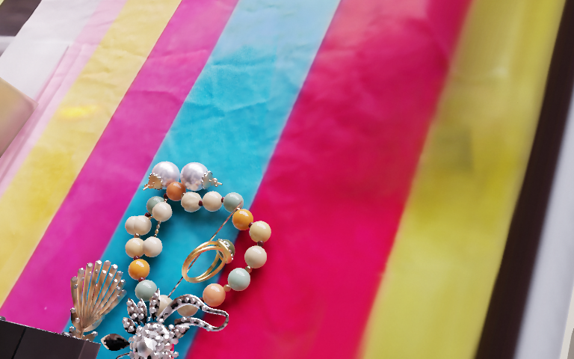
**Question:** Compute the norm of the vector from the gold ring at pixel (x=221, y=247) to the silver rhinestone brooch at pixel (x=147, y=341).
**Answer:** Approx. 4.8cm

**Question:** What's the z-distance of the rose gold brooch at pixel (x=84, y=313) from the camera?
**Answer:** Approx. 21.1cm

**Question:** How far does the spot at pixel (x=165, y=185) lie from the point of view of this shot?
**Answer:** Approx. 23.5cm

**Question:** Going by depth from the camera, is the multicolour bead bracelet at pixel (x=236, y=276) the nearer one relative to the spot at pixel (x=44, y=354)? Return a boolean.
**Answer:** False

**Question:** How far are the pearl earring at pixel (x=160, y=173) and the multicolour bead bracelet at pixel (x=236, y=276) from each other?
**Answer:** Approx. 7.0cm

